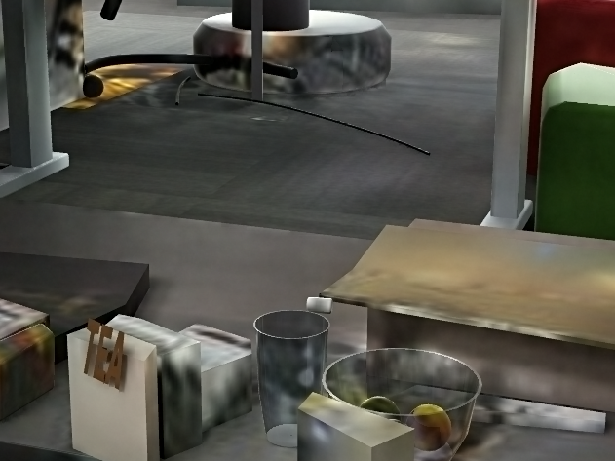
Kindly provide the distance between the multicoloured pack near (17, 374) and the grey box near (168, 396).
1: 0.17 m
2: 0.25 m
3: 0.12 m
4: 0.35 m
1

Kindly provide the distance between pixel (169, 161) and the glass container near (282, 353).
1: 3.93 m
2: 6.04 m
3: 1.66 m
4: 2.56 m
3

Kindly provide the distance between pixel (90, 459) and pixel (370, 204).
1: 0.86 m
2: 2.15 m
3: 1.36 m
3

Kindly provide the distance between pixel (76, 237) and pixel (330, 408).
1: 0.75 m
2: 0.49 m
1

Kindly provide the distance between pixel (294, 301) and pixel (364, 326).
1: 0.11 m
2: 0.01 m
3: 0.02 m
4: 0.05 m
1

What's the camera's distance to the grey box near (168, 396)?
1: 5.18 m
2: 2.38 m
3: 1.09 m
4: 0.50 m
3

